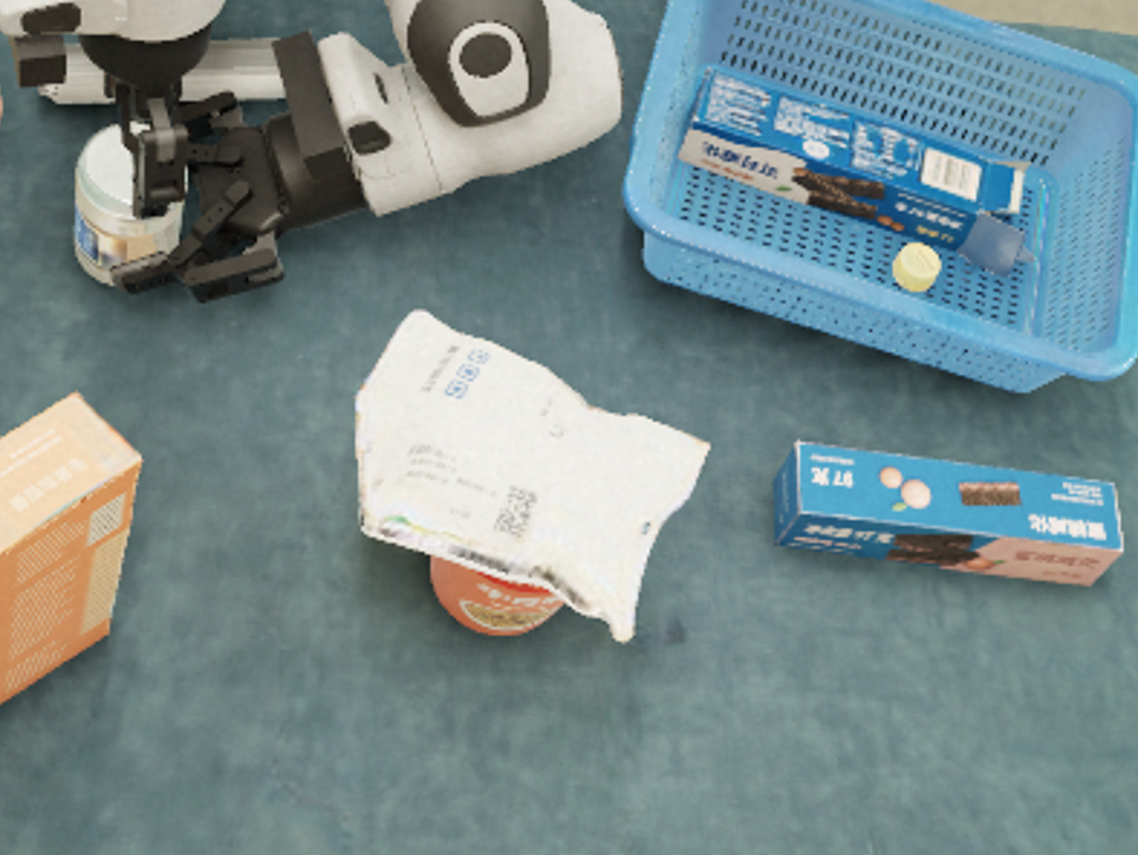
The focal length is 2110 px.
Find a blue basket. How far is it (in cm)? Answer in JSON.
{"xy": [1107, 154], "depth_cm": 150.4}
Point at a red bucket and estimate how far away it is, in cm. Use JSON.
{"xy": [515, 616], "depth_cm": 122.9}
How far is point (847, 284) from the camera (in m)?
1.341
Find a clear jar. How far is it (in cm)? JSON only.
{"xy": [105, 255], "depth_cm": 132.2}
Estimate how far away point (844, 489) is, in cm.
131.7
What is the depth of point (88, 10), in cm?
112.0
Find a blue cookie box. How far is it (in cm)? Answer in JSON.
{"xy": [824, 518], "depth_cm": 130.7}
